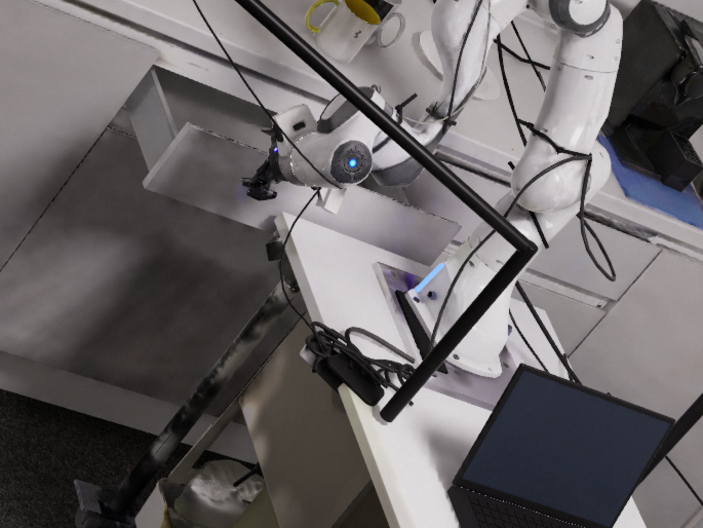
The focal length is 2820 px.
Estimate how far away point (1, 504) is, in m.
5.023
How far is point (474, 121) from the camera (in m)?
5.221
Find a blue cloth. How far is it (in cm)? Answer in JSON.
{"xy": [632, 183], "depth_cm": 545.7}
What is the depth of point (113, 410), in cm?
542.3
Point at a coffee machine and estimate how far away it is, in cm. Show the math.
Position in the image: (673, 52)
Edge pixels: (634, 168), (694, 18)
Span in the image = √((694 − 634)² + (168 − 18)²) = 162 px
Actual span ≈ 33.8 cm
Distance = focal length × actual span ÷ span in the image = 2820 × 33.8 ÷ 162 = 588.4 cm
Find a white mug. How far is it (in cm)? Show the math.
Position in the image: (356, 23)
Edge pixels: (313, 3), (364, 43)
Span in the image = √((364 − 313)² + (43 − 3)²) = 65 px
Actual span ≈ 11.6 cm
Distance = focal length × actual span ÷ span in the image = 2820 × 11.6 ÷ 65 = 503.3 cm
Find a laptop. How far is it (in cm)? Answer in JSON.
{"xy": [561, 438], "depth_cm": 447.5}
